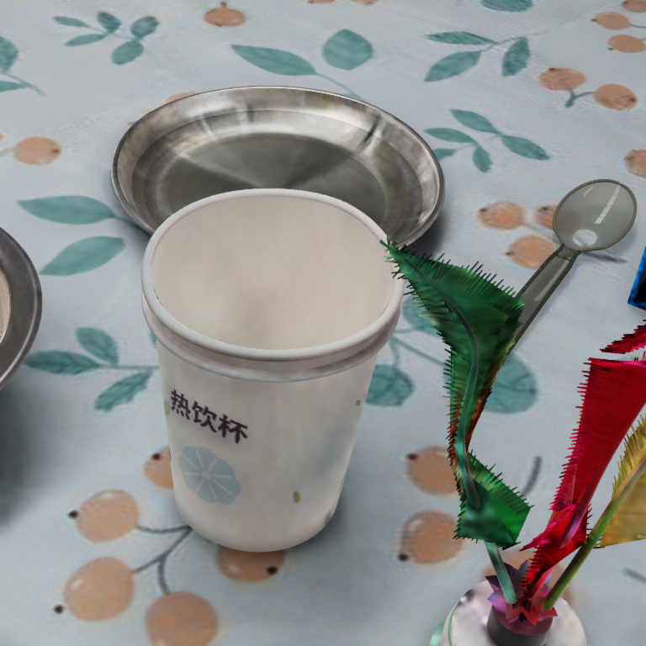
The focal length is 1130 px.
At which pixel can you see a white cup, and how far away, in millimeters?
(236, 438), 300 millimeters

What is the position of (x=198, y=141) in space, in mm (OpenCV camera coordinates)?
(-56, -81, 501)

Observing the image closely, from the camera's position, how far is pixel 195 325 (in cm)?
33.8

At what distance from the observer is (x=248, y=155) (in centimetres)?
49.6

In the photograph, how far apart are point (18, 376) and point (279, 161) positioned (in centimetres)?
16.4

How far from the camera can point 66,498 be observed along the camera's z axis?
0.347m

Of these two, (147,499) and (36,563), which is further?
(147,499)

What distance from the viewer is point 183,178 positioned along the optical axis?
1.571ft

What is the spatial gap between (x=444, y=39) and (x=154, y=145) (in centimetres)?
19.1

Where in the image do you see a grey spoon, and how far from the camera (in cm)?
[576,209], 47.9 cm

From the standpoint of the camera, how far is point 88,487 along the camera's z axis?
1.151 ft

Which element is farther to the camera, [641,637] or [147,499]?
[147,499]

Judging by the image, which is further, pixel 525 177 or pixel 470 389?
pixel 525 177

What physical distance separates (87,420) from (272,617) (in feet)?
0.320

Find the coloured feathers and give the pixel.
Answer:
[510,600]

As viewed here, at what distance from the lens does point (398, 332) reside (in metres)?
0.417

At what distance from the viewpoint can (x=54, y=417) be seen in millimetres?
372

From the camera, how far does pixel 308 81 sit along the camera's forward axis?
0.554 m

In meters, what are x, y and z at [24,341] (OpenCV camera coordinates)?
(-0.089, 0.005, 0.337)

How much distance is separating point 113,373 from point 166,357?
0.098 m
